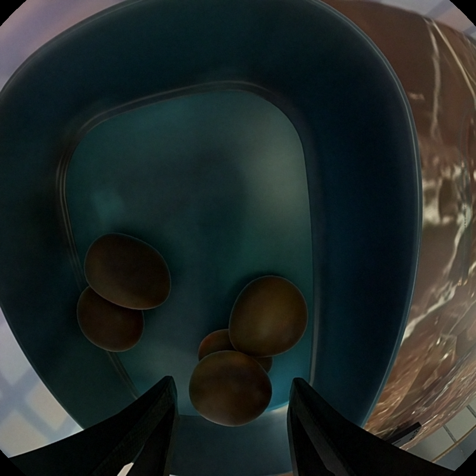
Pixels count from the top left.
Measured from the fingertips, the surface at 280,161 is 0.10 meters away.
Seen from the gripper's frame, the fingertips reach the surface at 204,451 by moving 0.02 meters left, 0.10 meters down and 0.01 meters forward.
In the gripper's forward direction, the gap from the tips to the surface at 210,118 measures 0.04 meters.
